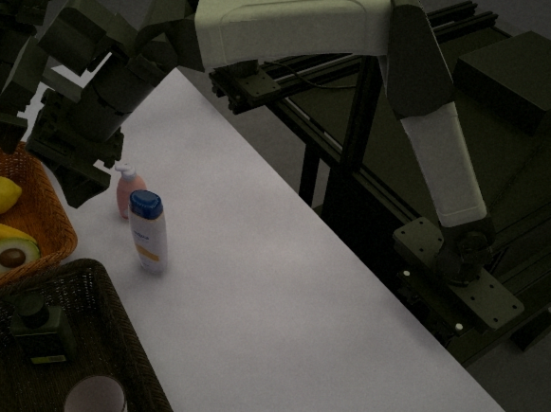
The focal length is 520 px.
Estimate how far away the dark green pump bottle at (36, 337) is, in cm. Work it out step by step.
Physical size ≈ 7.0 cm
Endpoints: (16, 341), (72, 332)
Size in pixels = √((72 - 16)² + (341 - 332)²) = 57 px
Depth = focal length · physical size / size in pixels = 520 · 7.0 / 57 = 63.9 cm
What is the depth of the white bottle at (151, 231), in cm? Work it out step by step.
Physical size ≈ 5.5 cm
Endpoints: (131, 234), (166, 229)
Size in pixels = √((166 - 131)² + (234 - 229)²) = 35 px
Depth = focal length · physical size / size in pixels = 520 · 5.5 / 35 = 81.7 cm
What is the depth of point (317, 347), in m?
0.757
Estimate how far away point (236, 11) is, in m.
0.492
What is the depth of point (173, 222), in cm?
91.5
